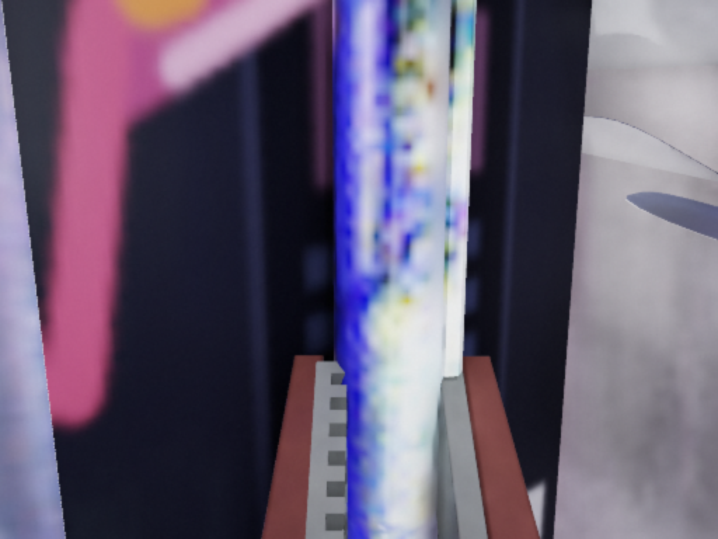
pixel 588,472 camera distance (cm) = 17.8
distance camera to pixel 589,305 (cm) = 17.2
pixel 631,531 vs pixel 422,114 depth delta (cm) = 8.3
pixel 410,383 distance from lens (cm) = 8.9
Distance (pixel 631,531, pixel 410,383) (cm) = 10.4
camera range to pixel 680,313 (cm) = 14.4
